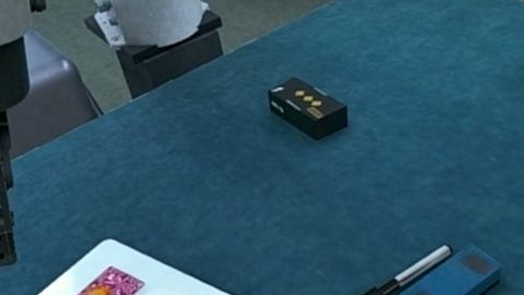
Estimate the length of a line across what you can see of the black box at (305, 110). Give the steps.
Real span ≈ 5.9 cm
Edges: (296, 128), (317, 90)
Span in pixels = √((317 − 296)² + (128 − 90)²) = 43 px
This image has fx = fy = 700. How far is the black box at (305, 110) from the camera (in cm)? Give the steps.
Depth = focal length × real span ÷ span in pixels = 700 × 5.9 ÷ 43 = 96.0 cm
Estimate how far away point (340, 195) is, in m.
0.825
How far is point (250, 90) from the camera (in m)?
1.028
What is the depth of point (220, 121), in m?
0.978
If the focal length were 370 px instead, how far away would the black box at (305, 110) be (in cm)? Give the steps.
Depth = focal length × real span ÷ span in pixels = 370 × 5.9 ÷ 43 = 50.8 cm
